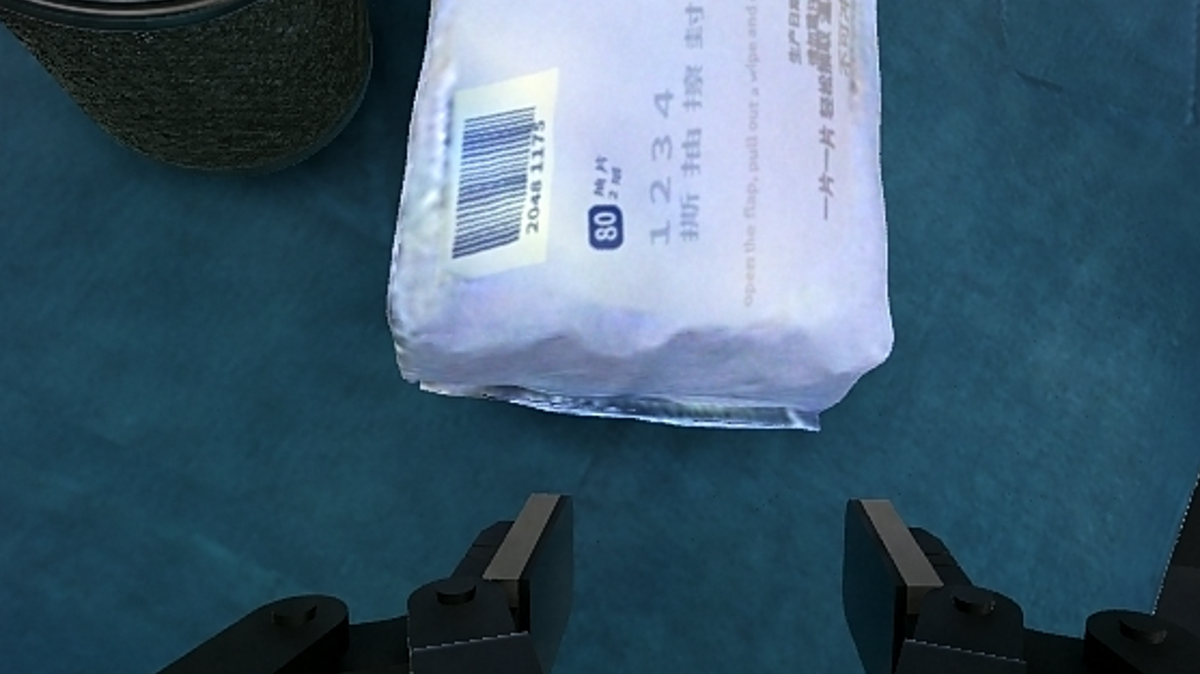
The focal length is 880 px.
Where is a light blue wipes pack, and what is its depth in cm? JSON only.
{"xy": [660, 171], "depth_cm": 18.3}
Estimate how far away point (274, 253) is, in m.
0.26
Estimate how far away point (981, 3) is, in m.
0.34
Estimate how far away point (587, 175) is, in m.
0.18
